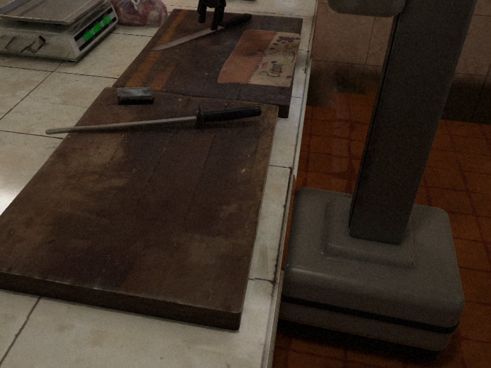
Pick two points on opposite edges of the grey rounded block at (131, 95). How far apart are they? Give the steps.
Real size ~ 7.9 cm
Endpoints: (117, 95), (153, 95)
Size in the image = 153 - 117 = 36 px
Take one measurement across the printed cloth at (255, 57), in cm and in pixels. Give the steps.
Real size ~ 16.9 cm
Endpoints: (229, 55), (295, 62)
Size in the image = sqrt((295 - 229)**2 + (62 - 55)**2) = 66 px
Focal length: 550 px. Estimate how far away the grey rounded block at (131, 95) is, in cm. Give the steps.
Depth = focal length * real size / size in the image = 550 * 7.9 / 36 = 120.7 cm
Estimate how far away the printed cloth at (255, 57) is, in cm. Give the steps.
Depth = focal length * real size / size in the image = 550 * 16.9 / 66 = 140.8 cm
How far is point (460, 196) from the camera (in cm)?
254.4
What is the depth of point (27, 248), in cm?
80.1
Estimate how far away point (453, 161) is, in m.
2.793
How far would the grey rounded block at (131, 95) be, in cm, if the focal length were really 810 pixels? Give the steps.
Depth = focal length * real size / size in the image = 810 * 7.9 / 36 = 177.8 cm
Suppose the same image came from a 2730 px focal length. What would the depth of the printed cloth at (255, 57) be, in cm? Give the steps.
Depth = focal length * real size / size in the image = 2730 * 16.9 / 66 = 699.0 cm
